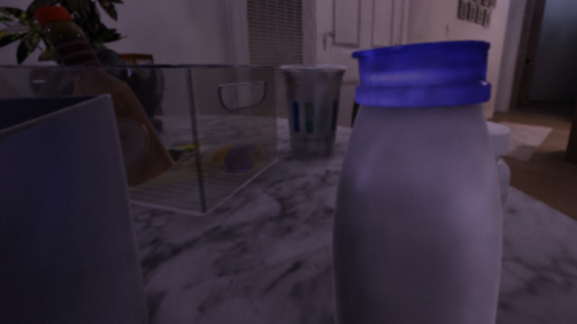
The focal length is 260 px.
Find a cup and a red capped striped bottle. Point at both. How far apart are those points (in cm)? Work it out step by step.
Cup: at (321, 89), depth ≈ 34.9 cm
Red capped striped bottle: at (64, 44), depth ≈ 23.6 cm
Difference across the image ≈ 23.3 cm
Depth difference = 34.9 − 23.6 = 11.3 cm
Distance = √(difference across the image² + depth difference²) = √(23.3² + 11.3²) = 25.9 cm
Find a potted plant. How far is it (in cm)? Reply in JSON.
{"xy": [2, 37], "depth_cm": 62.4}
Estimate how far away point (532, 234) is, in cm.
20.4
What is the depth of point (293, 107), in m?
0.366
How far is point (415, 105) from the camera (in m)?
0.067
